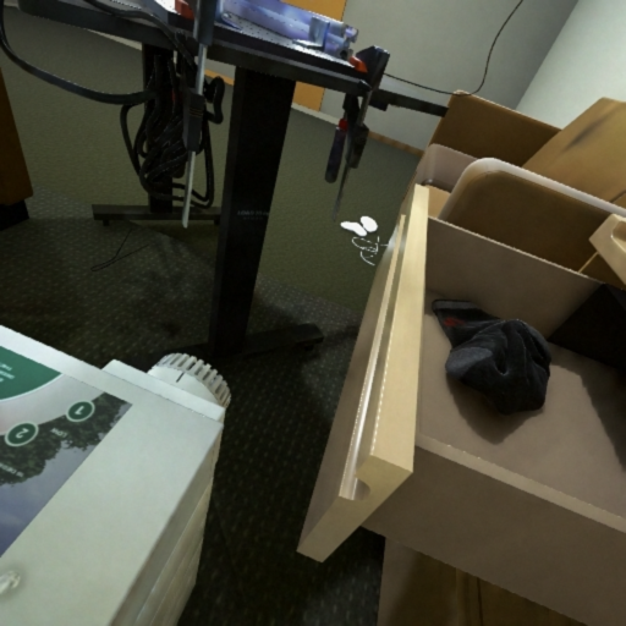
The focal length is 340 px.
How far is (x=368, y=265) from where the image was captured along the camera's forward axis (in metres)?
1.628

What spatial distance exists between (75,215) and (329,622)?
1459 millimetres

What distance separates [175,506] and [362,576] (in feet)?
2.245

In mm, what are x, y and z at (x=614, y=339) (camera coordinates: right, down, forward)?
(379, 33, 431)

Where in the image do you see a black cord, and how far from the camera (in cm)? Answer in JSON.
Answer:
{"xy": [113, 10], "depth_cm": 33.1}

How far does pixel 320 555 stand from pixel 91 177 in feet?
5.987

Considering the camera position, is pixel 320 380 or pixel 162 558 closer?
pixel 162 558

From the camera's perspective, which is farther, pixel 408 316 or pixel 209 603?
pixel 209 603

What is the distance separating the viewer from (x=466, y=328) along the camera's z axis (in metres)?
0.402

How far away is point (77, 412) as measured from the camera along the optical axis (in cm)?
17.8

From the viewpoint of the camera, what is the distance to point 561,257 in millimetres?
514

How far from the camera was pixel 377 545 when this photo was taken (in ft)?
2.356

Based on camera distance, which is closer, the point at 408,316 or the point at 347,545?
the point at 408,316

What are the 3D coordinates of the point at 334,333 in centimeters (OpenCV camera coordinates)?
(7.3, 6.9, 117.5)

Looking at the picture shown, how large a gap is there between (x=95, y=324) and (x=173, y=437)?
3.034ft

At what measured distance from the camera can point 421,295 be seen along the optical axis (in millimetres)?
237

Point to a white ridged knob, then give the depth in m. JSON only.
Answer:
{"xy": [223, 399], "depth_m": 0.242}

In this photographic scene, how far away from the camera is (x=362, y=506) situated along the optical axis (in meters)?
0.165

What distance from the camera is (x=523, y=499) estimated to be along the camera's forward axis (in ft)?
0.551
